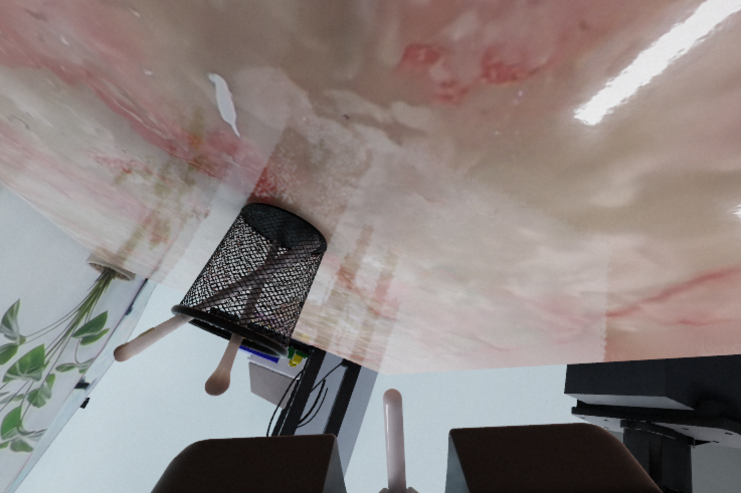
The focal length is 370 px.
(1) dist the black mesh holder near x=282, y=228 to the white brush near x=392, y=444 (centimetres)? Reply in plain English.
Solution: That's roughly 22 centimetres.
(2) Tell which is farther away: the black mesh holder near x=282, y=228 or the white brush near x=392, y=444. Reply in plain English.
Solution: The black mesh holder lies farther out.
(3) Let's figure out how wide the black mesh holder near x=282, y=228 is. I need it in centimetres. Reply in plain English.
Solution: Somewhere near 7 centimetres.
